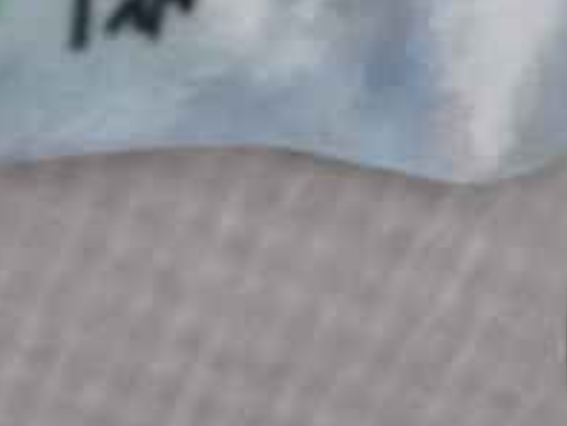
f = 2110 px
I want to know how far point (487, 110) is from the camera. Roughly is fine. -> It's about 32 centimeters away.
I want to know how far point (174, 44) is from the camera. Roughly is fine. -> It's about 30 centimeters away.
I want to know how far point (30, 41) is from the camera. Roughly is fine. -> It's about 30 centimeters away.
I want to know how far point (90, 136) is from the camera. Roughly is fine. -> It's about 32 centimeters away.
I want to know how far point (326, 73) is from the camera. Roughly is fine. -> It's about 31 centimeters away.
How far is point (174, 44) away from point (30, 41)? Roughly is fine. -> approx 2 centimeters
